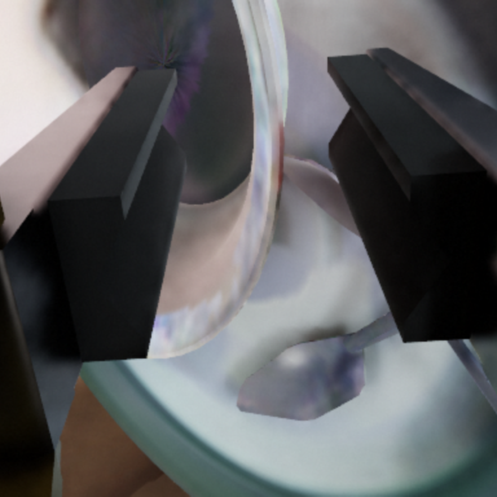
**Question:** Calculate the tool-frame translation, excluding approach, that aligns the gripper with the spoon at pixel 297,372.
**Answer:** Right 16 mm; down 99 mm.

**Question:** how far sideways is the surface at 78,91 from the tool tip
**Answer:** Left 57 mm.

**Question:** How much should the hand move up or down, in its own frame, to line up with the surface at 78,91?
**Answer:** Down 16 mm.

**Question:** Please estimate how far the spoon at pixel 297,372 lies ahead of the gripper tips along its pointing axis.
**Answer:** 48 mm.

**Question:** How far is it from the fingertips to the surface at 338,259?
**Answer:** 71 mm.

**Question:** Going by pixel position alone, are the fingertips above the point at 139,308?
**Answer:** Yes.

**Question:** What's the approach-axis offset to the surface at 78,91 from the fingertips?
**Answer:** 92 mm.

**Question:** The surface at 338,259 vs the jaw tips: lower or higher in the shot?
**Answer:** Lower.

